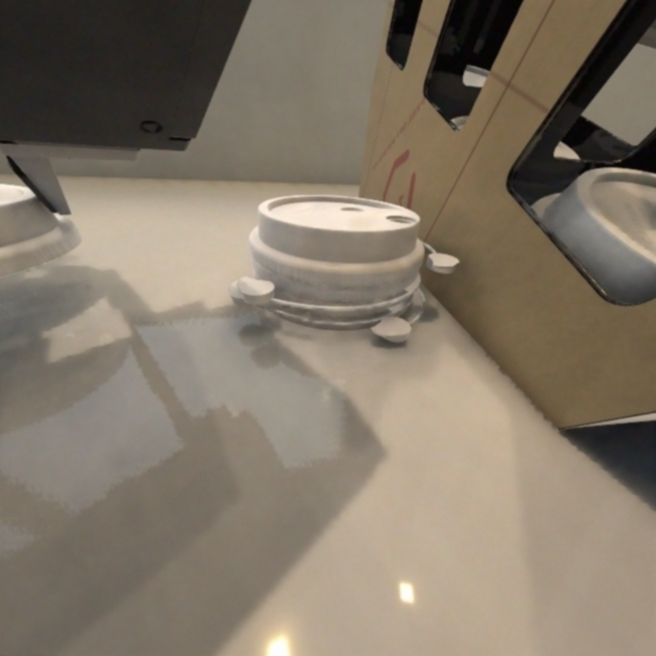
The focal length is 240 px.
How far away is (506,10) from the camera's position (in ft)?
0.639

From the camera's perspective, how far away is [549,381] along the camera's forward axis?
0.074m

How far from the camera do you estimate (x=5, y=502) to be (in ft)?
0.166

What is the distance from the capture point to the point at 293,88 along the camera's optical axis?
0.422 meters

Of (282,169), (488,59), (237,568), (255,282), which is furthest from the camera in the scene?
(282,169)

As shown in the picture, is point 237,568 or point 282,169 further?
point 282,169

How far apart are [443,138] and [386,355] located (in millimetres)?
119

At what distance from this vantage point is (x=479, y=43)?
0.686 ft

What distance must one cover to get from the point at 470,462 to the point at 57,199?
17.2 cm

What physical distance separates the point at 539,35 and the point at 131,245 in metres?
0.234

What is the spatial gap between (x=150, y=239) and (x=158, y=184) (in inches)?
11.99

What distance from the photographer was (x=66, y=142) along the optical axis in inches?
1.93

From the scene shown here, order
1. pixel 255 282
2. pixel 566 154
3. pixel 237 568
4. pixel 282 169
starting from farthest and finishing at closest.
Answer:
pixel 282 169
pixel 566 154
pixel 255 282
pixel 237 568

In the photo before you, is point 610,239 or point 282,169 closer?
point 610,239

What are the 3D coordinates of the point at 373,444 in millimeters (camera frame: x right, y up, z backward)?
(13, -32, -66)

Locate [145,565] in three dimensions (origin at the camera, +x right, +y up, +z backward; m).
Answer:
(-0.035, -0.045, -0.045)

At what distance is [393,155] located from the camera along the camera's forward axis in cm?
18.5

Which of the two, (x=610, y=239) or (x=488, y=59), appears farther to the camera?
(x=488, y=59)

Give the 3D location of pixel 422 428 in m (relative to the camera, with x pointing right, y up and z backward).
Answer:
(0.028, -0.030, -0.071)

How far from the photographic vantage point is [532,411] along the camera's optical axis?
7.8 centimetres

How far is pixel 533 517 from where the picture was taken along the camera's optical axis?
5.5 centimetres

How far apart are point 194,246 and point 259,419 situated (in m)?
0.162

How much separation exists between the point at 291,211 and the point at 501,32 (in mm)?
269
